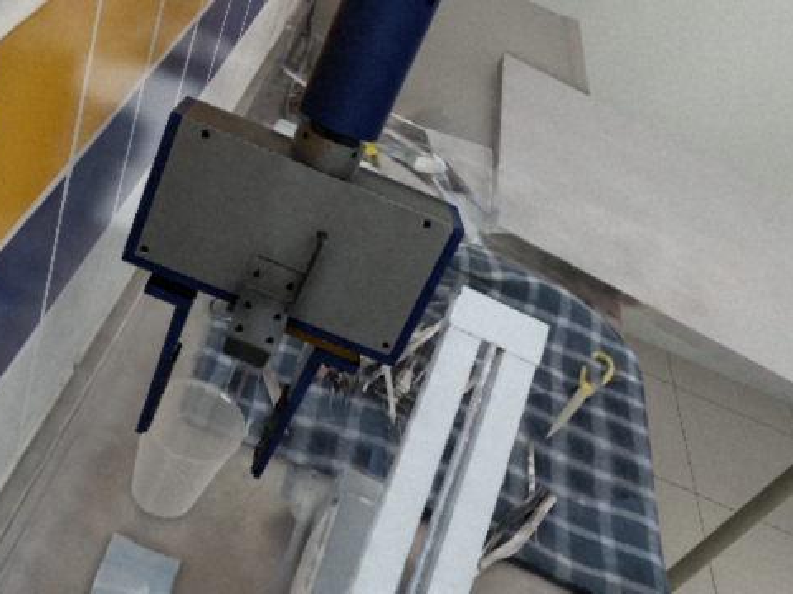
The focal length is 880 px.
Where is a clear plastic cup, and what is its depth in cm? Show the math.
Pixel: (208, 438)
Edges: (152, 514), (218, 386)
Size in the image = sqrt((218 - 152)^2 + (514 - 386)^2) = 144 px
Physical size ≈ 10.1 cm
Depth = focal length * physical size / size in the image = 880 * 10.1 / 144 = 61.7 cm
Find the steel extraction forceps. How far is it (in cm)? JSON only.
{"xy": [496, 555], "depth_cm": 68.9}
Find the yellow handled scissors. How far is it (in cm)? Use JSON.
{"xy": [587, 386], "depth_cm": 88.6}
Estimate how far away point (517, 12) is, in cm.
173.6
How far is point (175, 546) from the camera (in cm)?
61.1
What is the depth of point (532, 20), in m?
1.729
